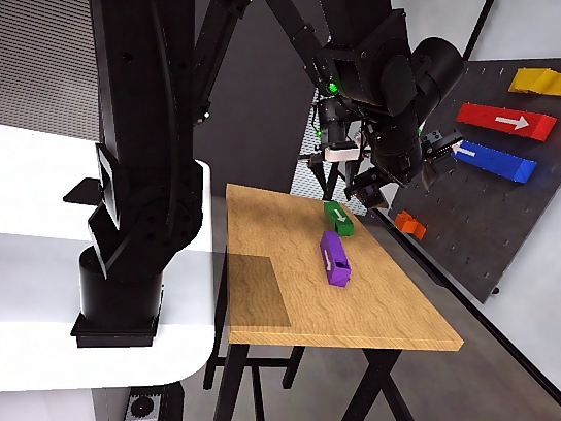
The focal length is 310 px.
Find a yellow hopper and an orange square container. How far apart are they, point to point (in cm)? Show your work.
Yellow hopper: at (523, 77), depth ~ 50.5 cm
Orange square container: at (403, 224), depth ~ 75.2 cm
Offset across the image ~ 24.3 cm
Depth offset = 75.2 - 50.5 = 24.7 cm
Straight-line distance = sqrt(offset across the image**2 + depth offset**2) = sqrt(24.3**2 + 24.7**2) = 34.6 cm
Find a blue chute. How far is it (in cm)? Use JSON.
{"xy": [492, 159], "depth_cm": 54.2}
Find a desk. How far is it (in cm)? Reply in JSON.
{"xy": [385, 314], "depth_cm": 47.1}
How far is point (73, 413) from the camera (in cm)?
50.0
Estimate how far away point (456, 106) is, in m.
0.686
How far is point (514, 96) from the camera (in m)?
0.551
